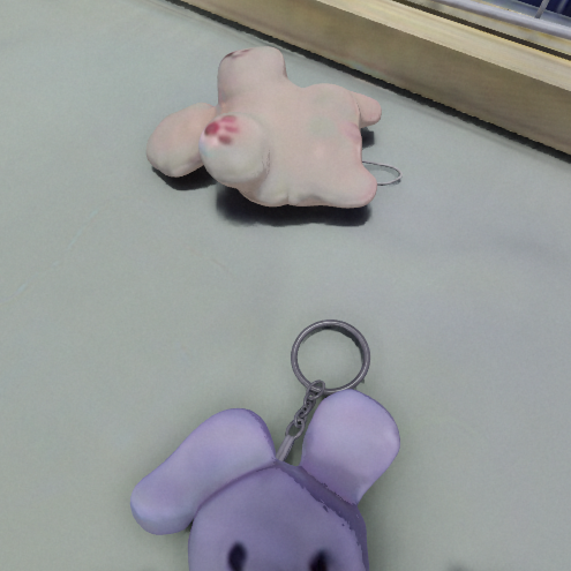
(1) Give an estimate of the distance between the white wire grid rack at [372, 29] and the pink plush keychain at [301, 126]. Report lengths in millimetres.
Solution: Around 89 mm
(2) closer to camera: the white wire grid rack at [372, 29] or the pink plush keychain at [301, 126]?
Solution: The pink plush keychain
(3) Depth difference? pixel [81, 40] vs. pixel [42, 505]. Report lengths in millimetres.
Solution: Around 137 mm
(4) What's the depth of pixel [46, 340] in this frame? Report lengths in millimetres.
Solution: Around 141 mm
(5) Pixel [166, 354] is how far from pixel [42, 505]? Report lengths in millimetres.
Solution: Around 61 mm
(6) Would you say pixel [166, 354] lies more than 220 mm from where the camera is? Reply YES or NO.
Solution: NO
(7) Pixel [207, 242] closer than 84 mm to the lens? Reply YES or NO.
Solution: NO
